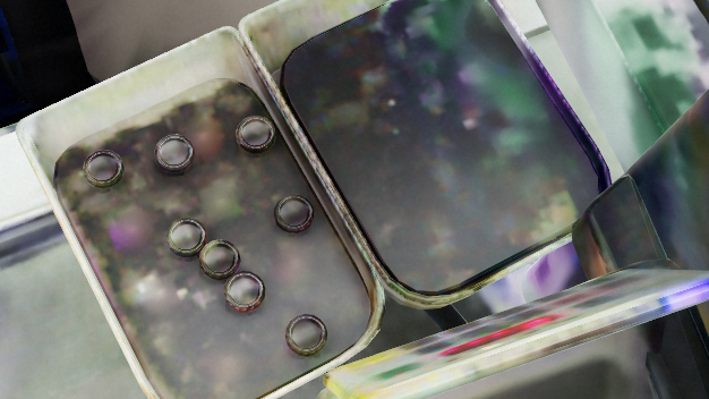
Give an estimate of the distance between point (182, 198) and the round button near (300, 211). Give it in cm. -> 4.1 centimetres
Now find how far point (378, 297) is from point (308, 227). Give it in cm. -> 3.7 centimetres
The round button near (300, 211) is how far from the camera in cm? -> 40.9 centimetres
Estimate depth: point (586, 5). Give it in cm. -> 43.3 centimetres
